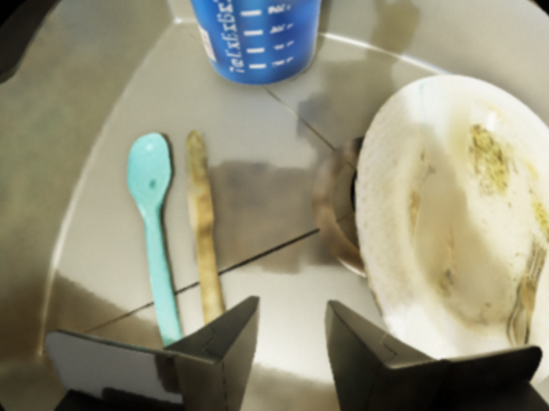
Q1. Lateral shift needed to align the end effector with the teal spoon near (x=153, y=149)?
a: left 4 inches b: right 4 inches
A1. a

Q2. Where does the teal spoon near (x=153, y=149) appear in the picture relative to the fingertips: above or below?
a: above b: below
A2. a

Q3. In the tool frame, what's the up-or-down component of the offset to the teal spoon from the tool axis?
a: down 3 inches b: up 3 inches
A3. b

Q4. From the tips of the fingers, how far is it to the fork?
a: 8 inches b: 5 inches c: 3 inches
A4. a

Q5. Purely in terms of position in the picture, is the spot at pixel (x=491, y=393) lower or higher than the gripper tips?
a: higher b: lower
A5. b

